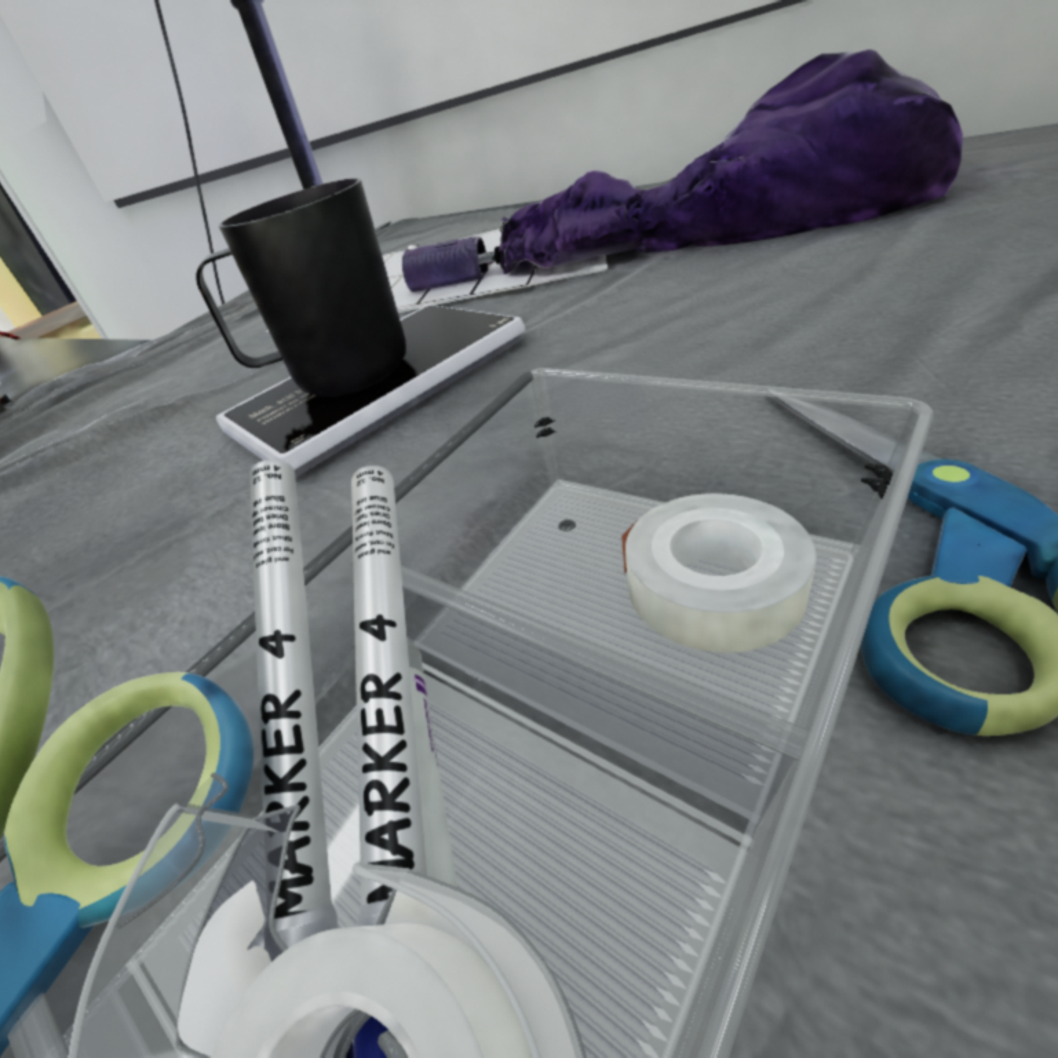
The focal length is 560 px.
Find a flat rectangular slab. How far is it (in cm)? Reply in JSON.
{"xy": [313, 440], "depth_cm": 31.4}
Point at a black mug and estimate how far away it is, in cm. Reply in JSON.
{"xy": [327, 336], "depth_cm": 31.6}
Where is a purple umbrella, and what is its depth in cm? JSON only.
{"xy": [852, 170], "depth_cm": 38.7}
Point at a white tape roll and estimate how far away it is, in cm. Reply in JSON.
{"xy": [718, 535], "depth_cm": 18.5}
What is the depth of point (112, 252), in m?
1.404
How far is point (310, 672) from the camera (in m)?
0.137
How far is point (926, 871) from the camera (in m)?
0.119
